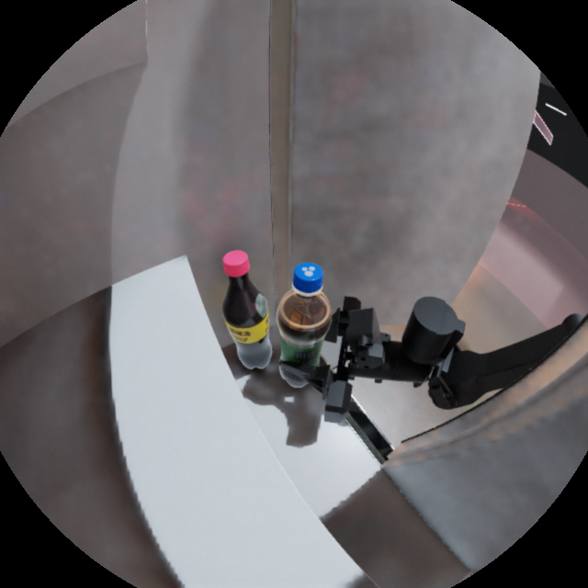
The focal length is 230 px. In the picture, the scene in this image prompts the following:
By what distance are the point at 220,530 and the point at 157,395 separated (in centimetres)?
11.4

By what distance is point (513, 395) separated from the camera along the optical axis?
4.76 inches

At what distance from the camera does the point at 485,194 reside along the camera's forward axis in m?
0.266

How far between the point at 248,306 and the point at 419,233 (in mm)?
300

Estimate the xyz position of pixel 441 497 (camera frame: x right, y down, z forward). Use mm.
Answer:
(185, 256, 163)

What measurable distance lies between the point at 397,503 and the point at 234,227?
1.633ft

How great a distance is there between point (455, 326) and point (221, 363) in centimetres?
23.8

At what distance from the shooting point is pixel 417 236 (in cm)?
34.5

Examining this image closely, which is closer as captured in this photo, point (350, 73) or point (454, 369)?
point (350, 73)

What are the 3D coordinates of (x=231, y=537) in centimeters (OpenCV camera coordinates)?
(-4.0, 15.4, 8.2)

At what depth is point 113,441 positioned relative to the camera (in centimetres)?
11.5

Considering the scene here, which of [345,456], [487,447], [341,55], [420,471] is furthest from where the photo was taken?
[345,456]

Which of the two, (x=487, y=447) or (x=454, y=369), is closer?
(x=487, y=447)

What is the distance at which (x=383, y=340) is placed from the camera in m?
0.287

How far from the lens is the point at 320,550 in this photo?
77 mm

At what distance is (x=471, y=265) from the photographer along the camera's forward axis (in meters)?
0.378

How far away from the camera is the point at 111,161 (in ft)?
0.499

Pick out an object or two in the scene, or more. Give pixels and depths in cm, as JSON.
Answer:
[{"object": "small cola bottle", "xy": [252, 342], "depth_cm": 32.9}]
